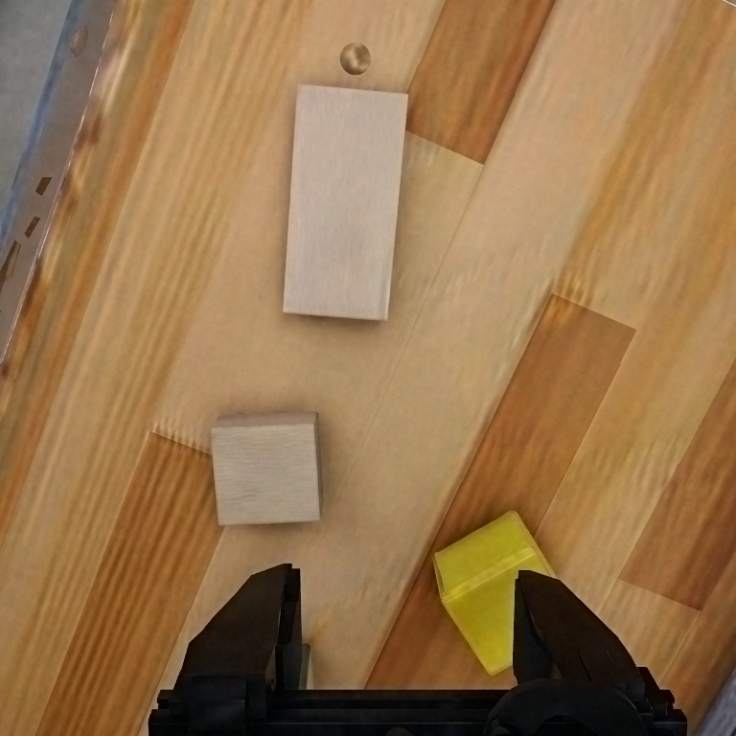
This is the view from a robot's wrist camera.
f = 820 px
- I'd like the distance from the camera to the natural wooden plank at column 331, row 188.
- approximately 21.7 cm
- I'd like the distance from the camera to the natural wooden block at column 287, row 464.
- approximately 23.5 cm
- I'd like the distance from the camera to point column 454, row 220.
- approximately 23.5 cm
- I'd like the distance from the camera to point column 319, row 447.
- approximately 24.5 cm
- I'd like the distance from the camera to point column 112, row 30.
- approximately 22.2 cm
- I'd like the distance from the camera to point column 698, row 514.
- approximately 25.6 cm
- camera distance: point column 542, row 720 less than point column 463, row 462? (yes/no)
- yes
